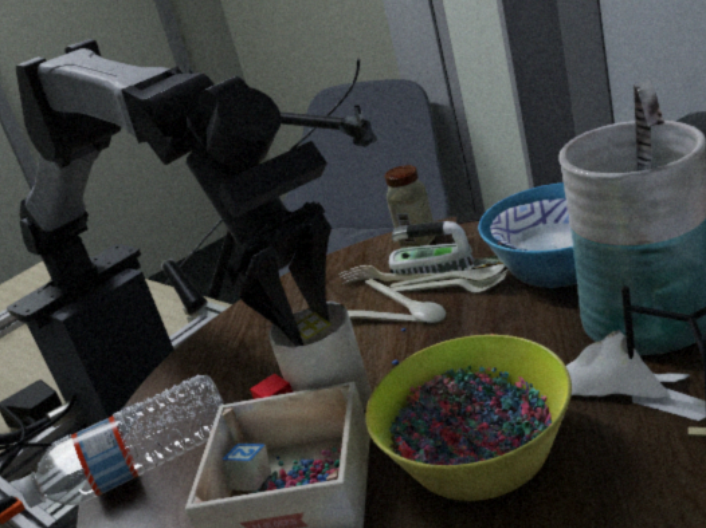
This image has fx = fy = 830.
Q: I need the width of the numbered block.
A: 0.041 metres
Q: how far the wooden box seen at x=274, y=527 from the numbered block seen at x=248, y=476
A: 0.076 metres
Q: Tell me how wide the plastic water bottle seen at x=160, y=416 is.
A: 0.065 metres
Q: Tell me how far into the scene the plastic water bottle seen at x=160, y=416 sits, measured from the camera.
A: 0.794 metres
